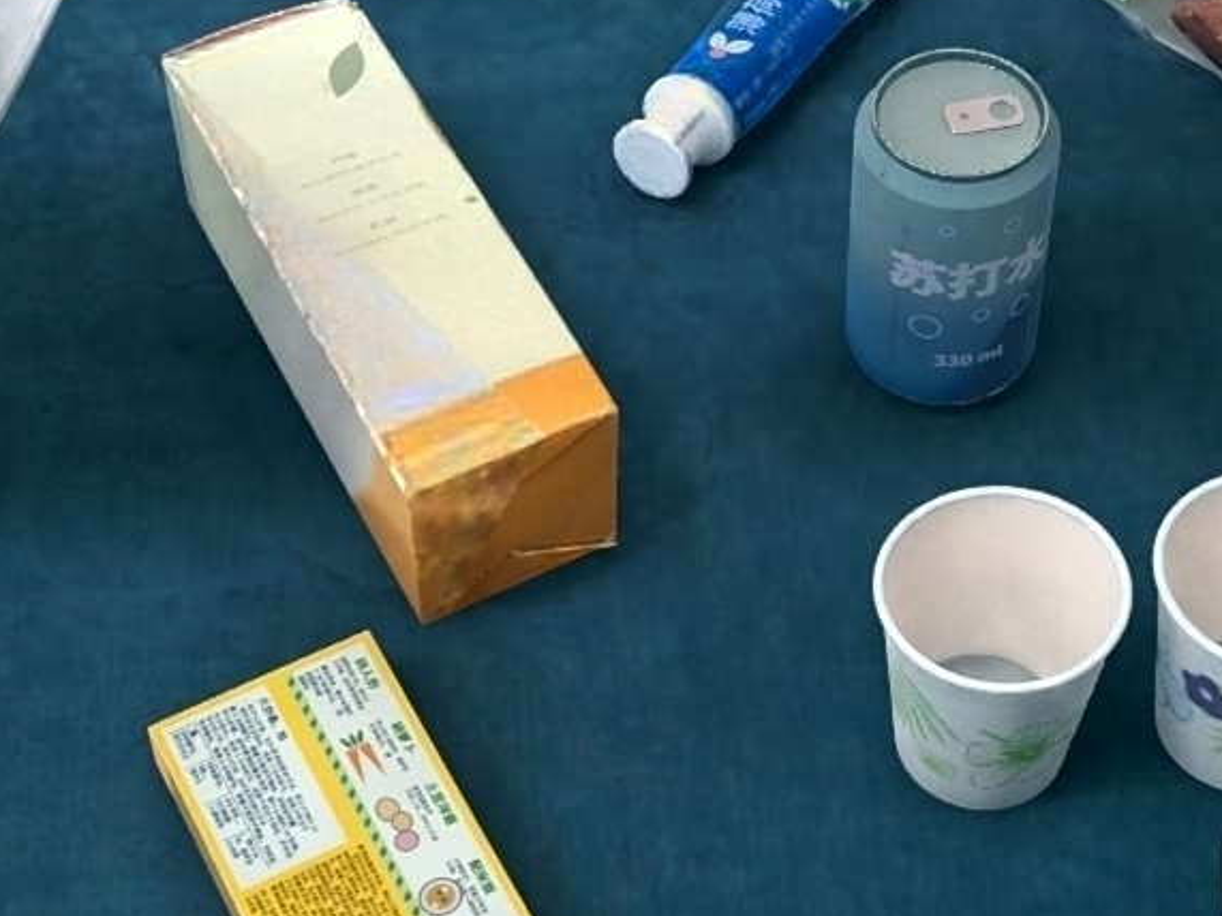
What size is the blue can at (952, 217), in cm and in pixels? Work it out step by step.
Real span ≈ 12.1 cm
Opposite edges: (943, 404), (962, 49)
Span in pixels = √((962 - 943)² + (404 - 49)²) = 356 px
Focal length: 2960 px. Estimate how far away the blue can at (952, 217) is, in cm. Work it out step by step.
Distance from the camera = focal length · real span / span in pixels = 2960 · 12.1 / 356 = 100.6 cm
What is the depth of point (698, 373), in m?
1.012
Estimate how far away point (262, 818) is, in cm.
88.4
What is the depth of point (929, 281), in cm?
94.3
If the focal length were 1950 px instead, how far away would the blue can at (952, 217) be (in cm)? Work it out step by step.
Distance from the camera = focal length · real span / span in pixels = 1950 · 12.1 / 356 = 66.3 cm
